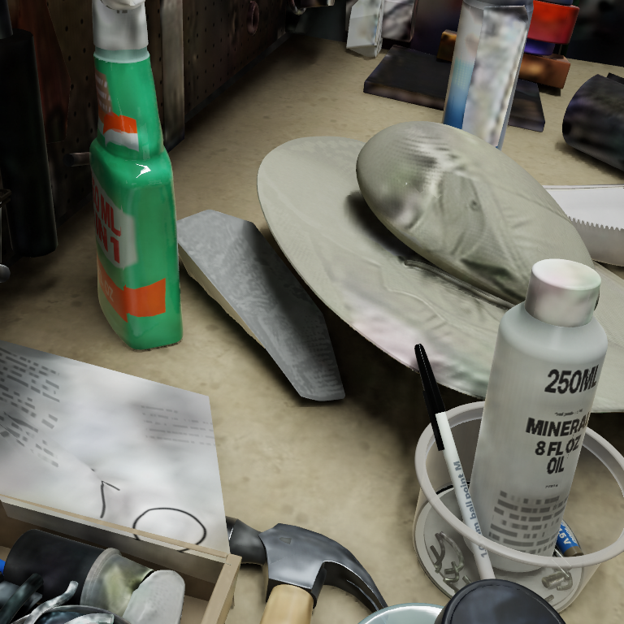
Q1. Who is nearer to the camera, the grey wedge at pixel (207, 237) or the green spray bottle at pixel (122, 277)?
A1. green spray bottle

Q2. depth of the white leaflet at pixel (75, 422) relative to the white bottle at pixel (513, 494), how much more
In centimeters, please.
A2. 7.9

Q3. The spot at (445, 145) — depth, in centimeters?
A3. 57.4

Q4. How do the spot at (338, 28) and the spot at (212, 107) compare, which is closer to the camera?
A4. spot at (212, 107)

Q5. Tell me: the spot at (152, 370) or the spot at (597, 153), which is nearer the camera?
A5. spot at (152, 370)

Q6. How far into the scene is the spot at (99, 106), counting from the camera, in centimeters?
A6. 52.6

